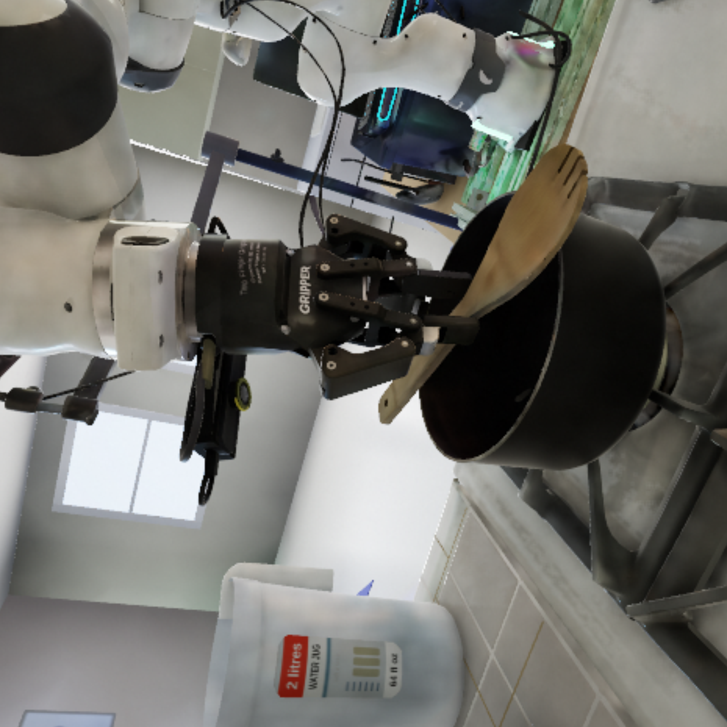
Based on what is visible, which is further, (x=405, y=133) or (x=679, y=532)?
(x=405, y=133)

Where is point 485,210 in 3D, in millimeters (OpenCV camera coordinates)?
(90, -113, 421)

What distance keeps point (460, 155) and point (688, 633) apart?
1114mm

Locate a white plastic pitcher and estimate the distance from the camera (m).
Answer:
[374,691], 0.477 m

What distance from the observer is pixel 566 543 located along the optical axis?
1.384ft

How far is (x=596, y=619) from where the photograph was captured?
0.389 meters

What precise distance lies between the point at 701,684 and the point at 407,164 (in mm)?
1140

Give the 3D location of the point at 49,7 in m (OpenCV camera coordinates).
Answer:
(-0.169, -0.192, 0.317)

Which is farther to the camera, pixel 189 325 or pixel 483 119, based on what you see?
pixel 483 119

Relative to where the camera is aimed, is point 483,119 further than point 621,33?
Yes

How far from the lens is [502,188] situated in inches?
40.46

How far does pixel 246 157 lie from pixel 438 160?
0.425 meters

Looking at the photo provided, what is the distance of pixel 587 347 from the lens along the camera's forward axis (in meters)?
0.314

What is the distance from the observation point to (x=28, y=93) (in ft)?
1.013

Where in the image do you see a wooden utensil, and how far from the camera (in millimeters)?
(543, 224), 321 millimeters

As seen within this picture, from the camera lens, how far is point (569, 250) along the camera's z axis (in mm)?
320

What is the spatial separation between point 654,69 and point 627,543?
0.357 meters

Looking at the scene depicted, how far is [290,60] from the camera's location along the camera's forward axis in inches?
45.89

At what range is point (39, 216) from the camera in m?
0.345
